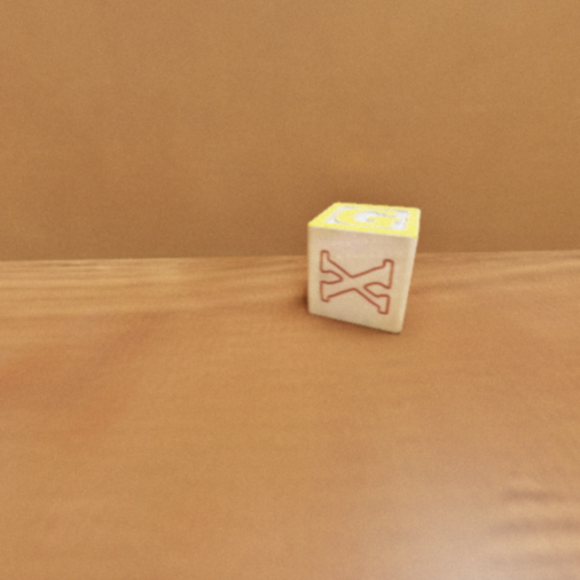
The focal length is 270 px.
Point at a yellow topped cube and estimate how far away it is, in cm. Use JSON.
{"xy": [382, 252], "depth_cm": 7.1}
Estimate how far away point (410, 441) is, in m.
0.05
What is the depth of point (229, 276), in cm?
11.4
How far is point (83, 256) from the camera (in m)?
0.16
